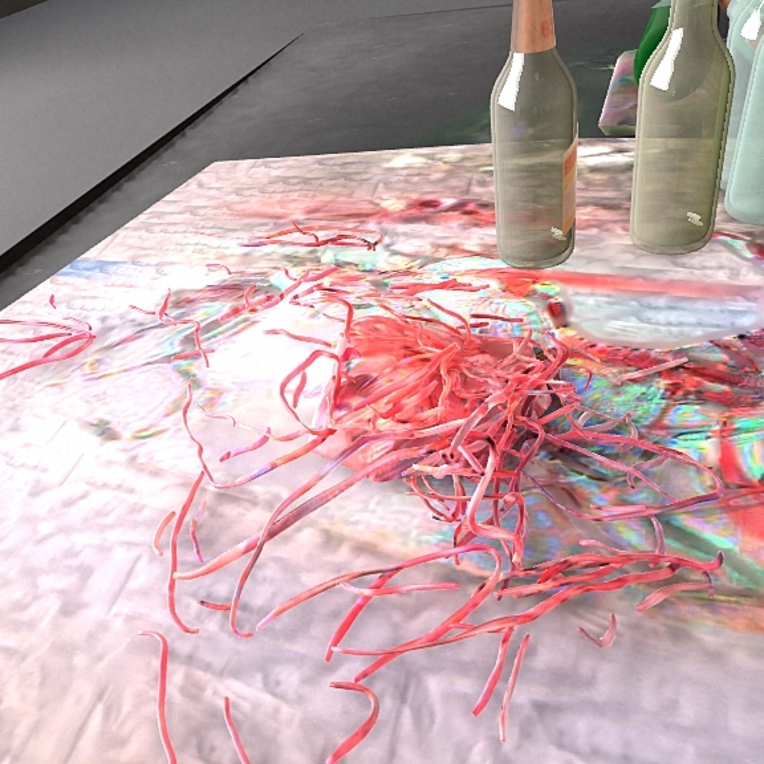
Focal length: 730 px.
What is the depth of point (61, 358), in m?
0.69
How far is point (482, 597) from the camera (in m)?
0.38
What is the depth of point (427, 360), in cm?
55.1
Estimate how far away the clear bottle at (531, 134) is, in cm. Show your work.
Real size ≈ 7.2 cm
Endpoints: (492, 134), (577, 134)
Size in the image = 577 - 492 = 85 px
Depth = focal length · real size / size in the image = 730 · 7.2 / 85 = 61.8 cm
